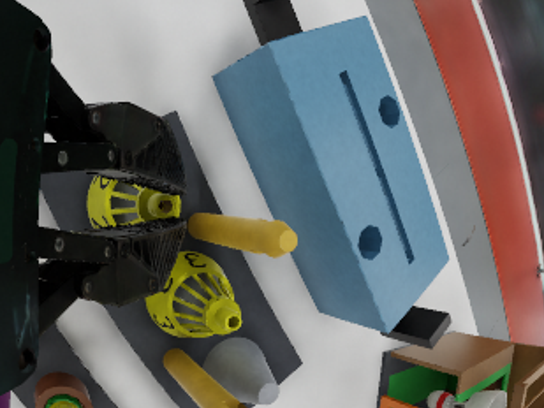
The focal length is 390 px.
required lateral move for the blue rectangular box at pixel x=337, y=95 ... right
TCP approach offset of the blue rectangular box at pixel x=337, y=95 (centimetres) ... 8
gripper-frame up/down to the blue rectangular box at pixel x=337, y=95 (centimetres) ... up 8
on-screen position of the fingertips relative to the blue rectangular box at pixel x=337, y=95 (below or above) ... below
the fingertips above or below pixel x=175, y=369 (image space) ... above
